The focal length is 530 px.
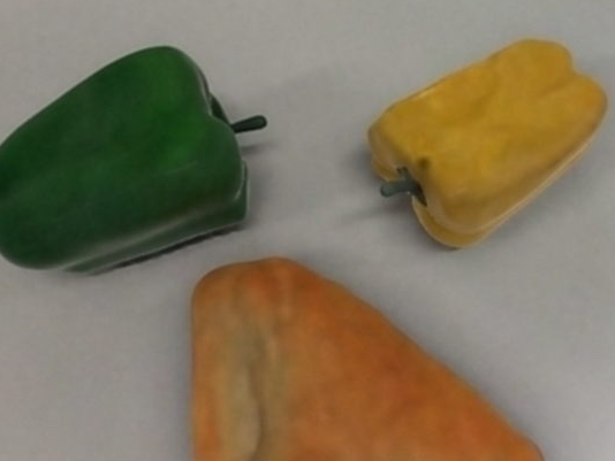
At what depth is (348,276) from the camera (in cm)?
22.3

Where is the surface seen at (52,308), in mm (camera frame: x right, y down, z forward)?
(-99, 31, 248)

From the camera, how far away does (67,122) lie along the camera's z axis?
0.675 ft

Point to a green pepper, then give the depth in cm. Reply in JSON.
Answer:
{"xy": [154, 185], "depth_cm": 18.3}

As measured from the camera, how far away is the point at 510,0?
0.818 feet

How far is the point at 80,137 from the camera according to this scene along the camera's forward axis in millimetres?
201

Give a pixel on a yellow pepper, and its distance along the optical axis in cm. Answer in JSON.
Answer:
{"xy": [480, 133], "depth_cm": 17.2}

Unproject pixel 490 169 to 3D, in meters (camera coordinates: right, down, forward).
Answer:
(0.062, -0.021, 0.165)

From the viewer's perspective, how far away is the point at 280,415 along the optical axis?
0.180 meters

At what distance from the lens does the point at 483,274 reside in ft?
0.690

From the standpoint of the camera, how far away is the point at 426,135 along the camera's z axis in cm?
17.6

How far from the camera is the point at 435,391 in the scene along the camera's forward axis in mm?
174
